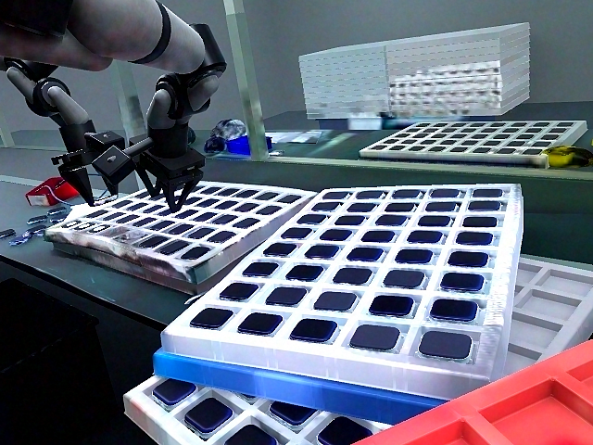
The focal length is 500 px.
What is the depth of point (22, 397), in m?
1.43
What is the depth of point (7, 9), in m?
0.33
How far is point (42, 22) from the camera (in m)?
0.34
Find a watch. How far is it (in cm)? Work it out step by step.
Pixel: (413, 280)
Edges: (384, 278), (425, 280)
Size in the image = sqrt((425 - 384)**2 + (280 - 278)**2) = 41 px
Real size ~ 4.4 cm
Depth = focal length * real size / size in the image = 500 * 4.4 / 41 = 53.7 cm
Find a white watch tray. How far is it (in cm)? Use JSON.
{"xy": [177, 267], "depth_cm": 77.4}
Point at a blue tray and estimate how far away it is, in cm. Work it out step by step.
Pixel: (366, 402)
Edges: (296, 405), (301, 375)
Size in the image = sqrt((301 - 296)**2 + (405 - 375)**2) = 30 px
Real size ~ 2.9 cm
Depth = focal length * real size / size in the image = 500 * 2.9 / 30 = 48.3 cm
